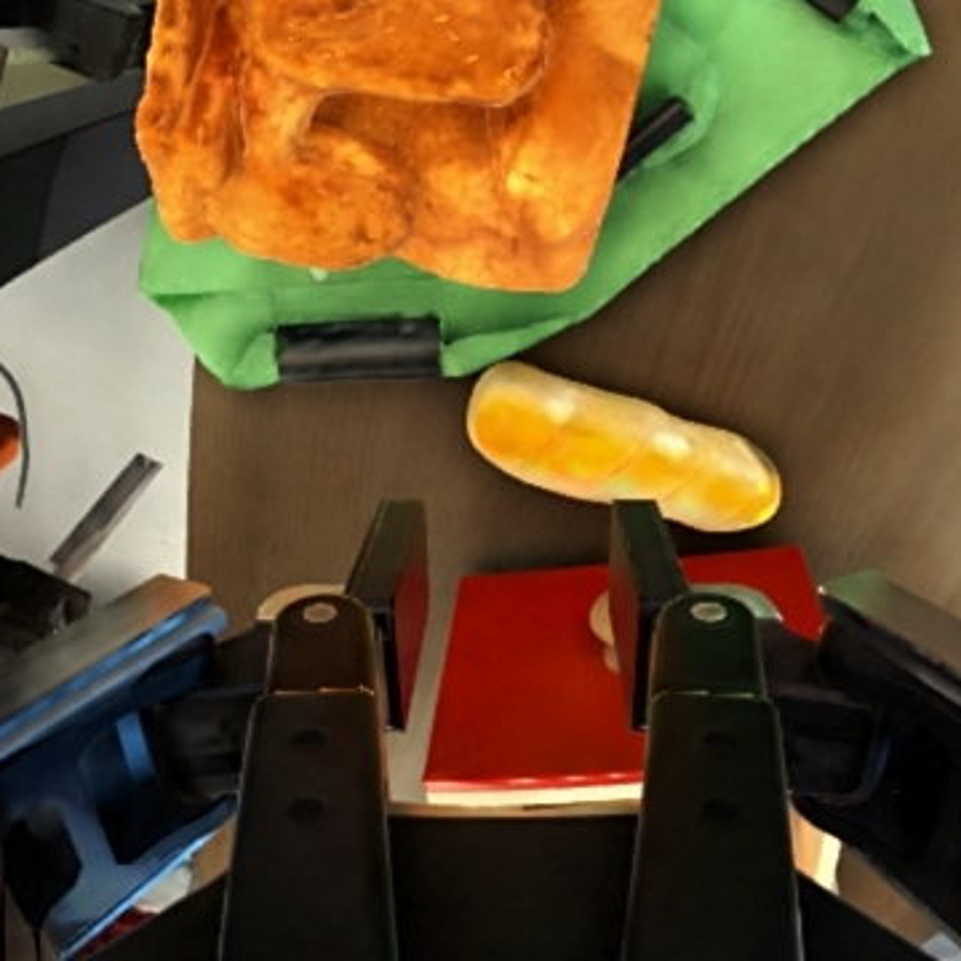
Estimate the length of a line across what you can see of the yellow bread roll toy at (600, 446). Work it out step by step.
Actual size ≈ 9.8 cm
Edges: (470, 406), (779, 502)
Size in pixels = √((779 - 470)² + (502 - 406)²) = 324 px
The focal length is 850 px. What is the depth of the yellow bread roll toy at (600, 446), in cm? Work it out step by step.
Distance = focal length × actual size / size in pixels = 850 × 9.8 / 324 = 25.7 cm
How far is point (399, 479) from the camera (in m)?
0.28
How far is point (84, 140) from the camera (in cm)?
38.2
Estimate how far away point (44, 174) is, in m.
0.36
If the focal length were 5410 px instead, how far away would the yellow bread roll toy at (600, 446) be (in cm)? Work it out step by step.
Distance = focal length × actual size / size in pixels = 5410 × 9.8 / 324 = 163.6 cm
